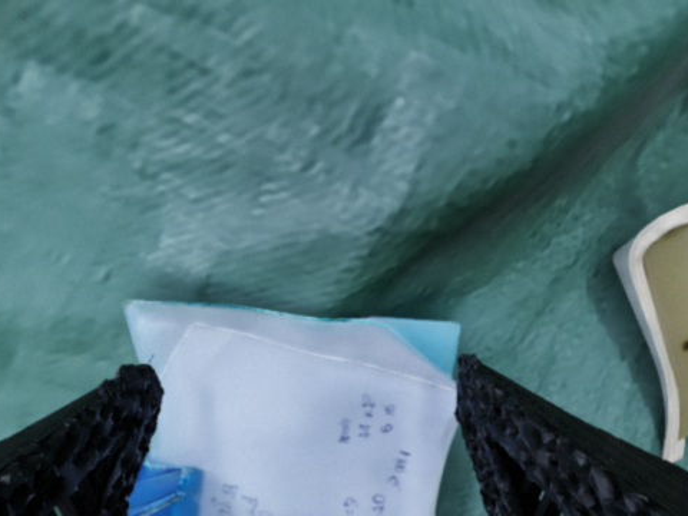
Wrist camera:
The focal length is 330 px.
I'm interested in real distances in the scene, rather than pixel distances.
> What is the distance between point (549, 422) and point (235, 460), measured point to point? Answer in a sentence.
I get 12.9 cm.
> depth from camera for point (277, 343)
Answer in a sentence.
It's 12.7 cm away.
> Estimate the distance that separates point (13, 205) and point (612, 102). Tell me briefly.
About 21.6 cm.
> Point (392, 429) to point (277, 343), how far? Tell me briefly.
approx 6.3 cm
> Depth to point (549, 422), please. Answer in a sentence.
I'd estimate 6.3 cm.
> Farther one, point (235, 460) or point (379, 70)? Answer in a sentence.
The more distant is point (235, 460).
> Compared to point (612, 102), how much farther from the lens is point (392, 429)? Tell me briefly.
by 3.3 cm
